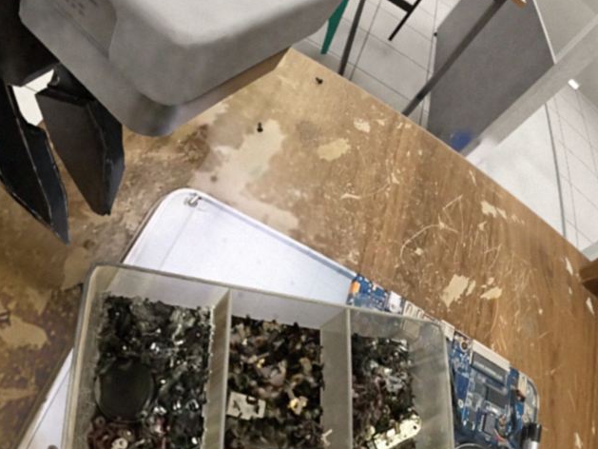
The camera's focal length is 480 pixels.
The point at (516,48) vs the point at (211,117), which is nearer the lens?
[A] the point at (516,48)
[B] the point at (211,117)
B
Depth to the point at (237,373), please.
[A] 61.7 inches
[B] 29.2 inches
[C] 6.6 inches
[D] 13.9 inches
C
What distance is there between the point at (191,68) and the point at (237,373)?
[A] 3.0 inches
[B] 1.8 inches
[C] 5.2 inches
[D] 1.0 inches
C
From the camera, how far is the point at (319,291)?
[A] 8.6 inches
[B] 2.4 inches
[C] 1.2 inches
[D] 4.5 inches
A
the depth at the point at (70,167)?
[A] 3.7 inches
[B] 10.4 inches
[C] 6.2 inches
C
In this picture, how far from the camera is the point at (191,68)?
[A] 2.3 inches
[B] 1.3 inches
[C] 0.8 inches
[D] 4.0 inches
A
